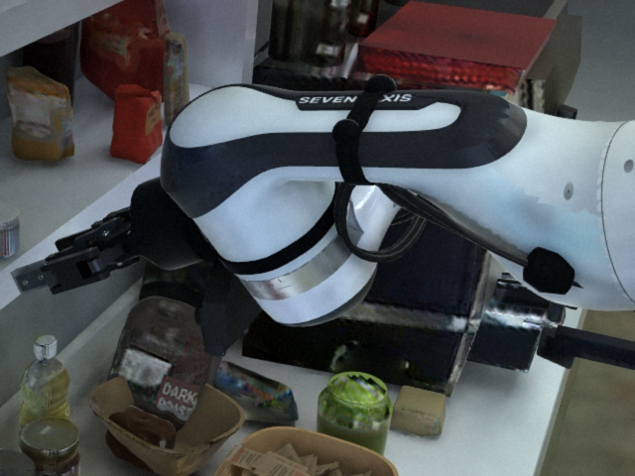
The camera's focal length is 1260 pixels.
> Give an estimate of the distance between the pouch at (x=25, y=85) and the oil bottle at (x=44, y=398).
Approximately 1.5 feet.
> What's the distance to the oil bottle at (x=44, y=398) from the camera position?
Approximately 5.2 feet.
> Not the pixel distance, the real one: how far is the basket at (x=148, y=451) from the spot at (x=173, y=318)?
Approximately 0.7 feet.
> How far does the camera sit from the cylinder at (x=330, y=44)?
Approximately 5.9 feet.
